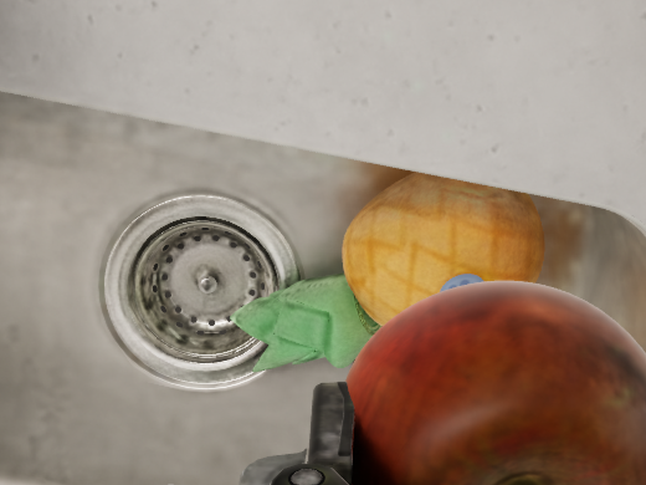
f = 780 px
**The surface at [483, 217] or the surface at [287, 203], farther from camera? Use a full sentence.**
Between the surface at [483, 217] and the surface at [287, 203], the greater distance from the camera belongs to the surface at [287, 203].

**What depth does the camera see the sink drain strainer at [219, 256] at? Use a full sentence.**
Measured from the camera, the sink drain strainer at [219, 256] is 466 millimeters away.

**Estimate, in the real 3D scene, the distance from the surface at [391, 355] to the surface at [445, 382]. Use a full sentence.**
The distance separating the surface at [391, 355] and the surface at [445, 382] is roughly 16 millimeters.

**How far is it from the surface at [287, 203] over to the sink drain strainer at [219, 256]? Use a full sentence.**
The direct distance between the surface at [287, 203] and the sink drain strainer at [219, 256] works out to 64 millimeters.

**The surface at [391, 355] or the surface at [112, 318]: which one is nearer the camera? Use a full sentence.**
Looking at the surface at [391, 355] and the surface at [112, 318], the camera sits closer to the surface at [391, 355].

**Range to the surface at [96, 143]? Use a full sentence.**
The depth of the surface at [96, 143] is 421 millimeters.

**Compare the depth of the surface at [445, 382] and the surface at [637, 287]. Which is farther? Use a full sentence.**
Between the surface at [445, 382] and the surface at [637, 287], the object deeper in the scene is the surface at [637, 287].

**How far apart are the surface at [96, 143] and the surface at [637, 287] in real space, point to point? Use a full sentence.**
Between the surface at [96, 143] and the surface at [637, 287], the distance is 282 millimeters.

